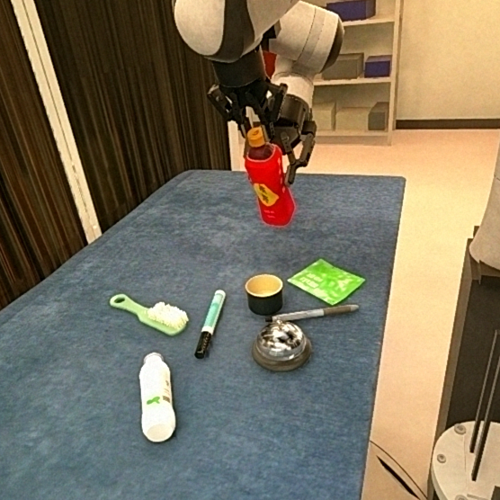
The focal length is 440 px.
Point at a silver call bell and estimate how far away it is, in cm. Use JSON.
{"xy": [288, 347], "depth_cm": 57.1}
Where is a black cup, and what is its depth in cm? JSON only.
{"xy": [269, 296], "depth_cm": 65.8}
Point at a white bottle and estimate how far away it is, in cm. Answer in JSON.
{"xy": [155, 368], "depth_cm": 55.4}
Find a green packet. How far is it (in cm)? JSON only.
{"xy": [315, 276], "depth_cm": 74.8}
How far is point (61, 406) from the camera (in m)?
0.565
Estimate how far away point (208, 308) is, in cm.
71.5
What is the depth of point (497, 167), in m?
0.666
